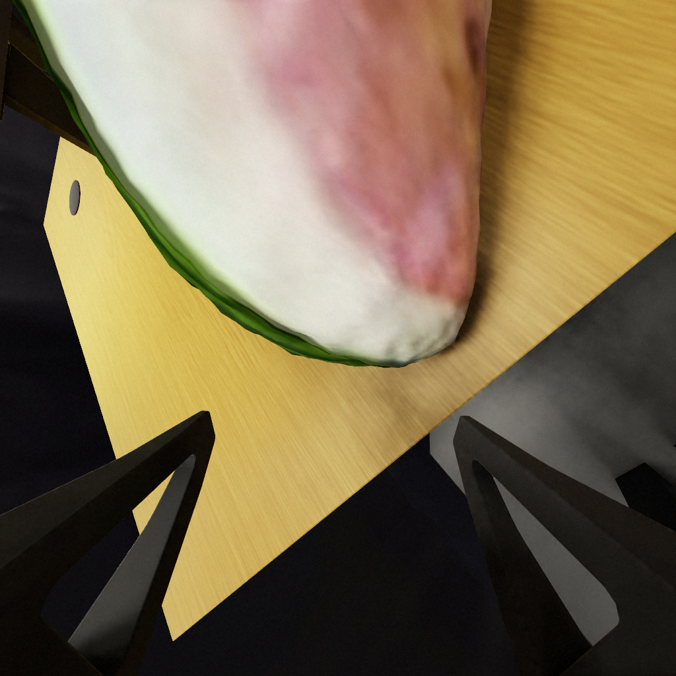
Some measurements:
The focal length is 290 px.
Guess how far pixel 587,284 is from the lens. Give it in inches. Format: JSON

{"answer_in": 4.6}

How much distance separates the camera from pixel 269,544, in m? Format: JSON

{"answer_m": 0.226}

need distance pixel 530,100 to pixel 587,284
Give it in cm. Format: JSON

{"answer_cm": 8.5}

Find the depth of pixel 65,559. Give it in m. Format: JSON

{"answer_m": 0.051}

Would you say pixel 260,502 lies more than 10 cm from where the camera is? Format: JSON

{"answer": true}

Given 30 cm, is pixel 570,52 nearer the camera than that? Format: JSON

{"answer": true}

